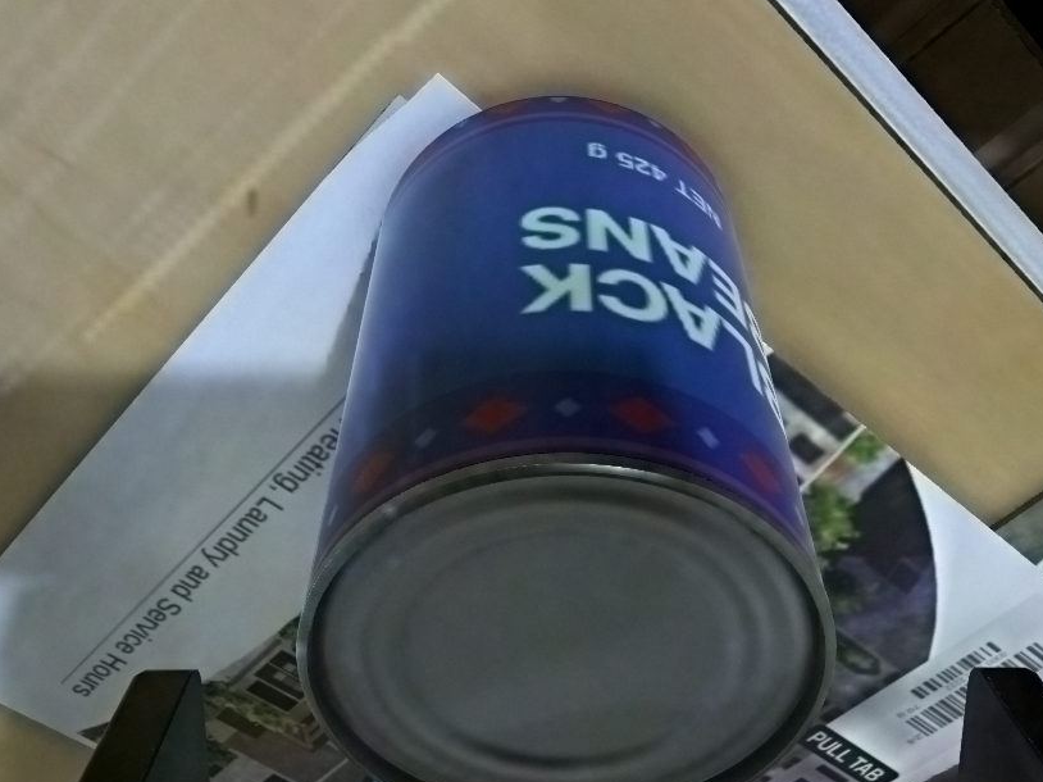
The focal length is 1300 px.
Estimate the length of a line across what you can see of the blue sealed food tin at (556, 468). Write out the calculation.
Physical span ≈ 6.8 cm
Edges: (319, 529), (780, 412)
Span in pixels = √((780 − 319)² + (529 − 412)²) = 476 px
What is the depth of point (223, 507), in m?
0.310
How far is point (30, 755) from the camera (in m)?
0.375
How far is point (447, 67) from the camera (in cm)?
24.7
